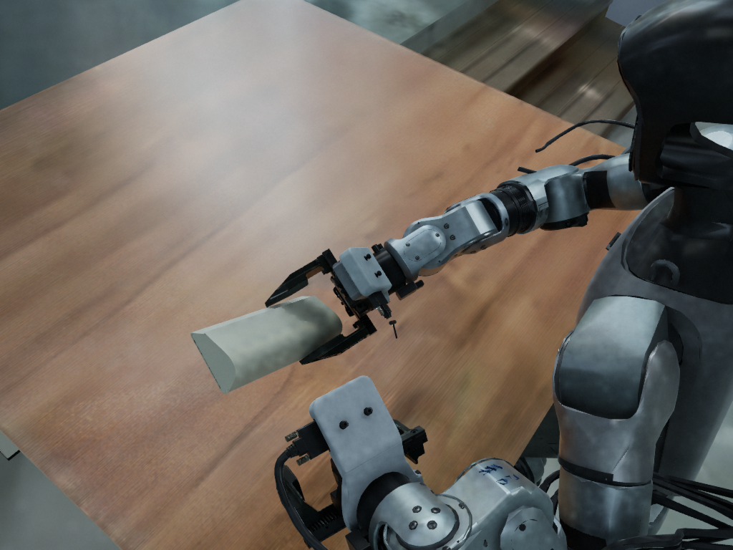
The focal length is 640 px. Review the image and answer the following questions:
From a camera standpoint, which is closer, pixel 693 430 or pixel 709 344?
pixel 709 344

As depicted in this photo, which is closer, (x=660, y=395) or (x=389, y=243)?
(x=660, y=395)

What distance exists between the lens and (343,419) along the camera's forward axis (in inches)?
17.41

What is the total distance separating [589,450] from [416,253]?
0.932 ft

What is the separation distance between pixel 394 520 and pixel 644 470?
188mm

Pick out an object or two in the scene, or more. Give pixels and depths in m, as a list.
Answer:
- pale grey oblong block (306, 318): 0.680 m

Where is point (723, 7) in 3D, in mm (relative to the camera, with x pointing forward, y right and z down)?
(396, 221, -166)

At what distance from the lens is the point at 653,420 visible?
0.45 m

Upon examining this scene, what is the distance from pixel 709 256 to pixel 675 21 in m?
0.18

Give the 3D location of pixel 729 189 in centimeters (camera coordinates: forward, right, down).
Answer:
(46.5, 26.5, -6.2)

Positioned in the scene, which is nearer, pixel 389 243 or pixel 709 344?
pixel 709 344

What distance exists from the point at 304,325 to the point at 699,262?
373 mm

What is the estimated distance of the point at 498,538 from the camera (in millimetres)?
390

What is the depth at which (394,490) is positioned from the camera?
16.64 inches

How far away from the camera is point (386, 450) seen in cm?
44.6

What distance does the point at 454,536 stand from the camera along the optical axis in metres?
0.38

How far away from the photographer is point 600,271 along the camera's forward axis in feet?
1.78

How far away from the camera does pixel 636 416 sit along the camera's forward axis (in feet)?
1.44
